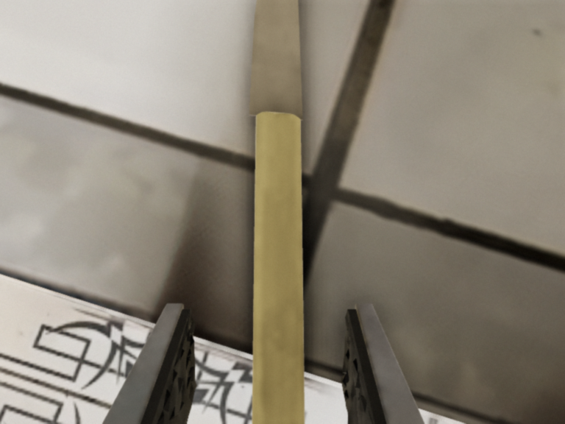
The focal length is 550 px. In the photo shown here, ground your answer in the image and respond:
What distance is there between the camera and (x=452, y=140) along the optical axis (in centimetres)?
16.9

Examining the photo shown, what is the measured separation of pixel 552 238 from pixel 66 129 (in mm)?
149

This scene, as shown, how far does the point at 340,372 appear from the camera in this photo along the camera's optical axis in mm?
149

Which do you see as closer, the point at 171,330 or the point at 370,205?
the point at 171,330

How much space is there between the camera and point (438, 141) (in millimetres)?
169

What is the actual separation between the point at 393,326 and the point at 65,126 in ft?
0.377

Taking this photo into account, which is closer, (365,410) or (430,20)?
(365,410)

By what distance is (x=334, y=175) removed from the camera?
0.542 feet

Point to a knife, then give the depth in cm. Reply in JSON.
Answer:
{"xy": [286, 302], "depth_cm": 14.5}

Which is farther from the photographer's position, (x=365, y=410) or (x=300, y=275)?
(x=300, y=275)

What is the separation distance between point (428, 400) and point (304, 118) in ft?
0.291

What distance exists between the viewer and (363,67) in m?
0.176

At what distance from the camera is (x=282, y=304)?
0.145m

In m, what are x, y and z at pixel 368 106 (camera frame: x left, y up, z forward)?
(-0.027, 0.033, 0.172)

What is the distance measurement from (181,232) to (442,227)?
3.00 inches

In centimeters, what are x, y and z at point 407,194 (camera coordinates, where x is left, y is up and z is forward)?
(-3.7, 0.5, 16.4)

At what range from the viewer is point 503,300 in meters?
0.155

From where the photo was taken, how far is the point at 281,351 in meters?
0.141
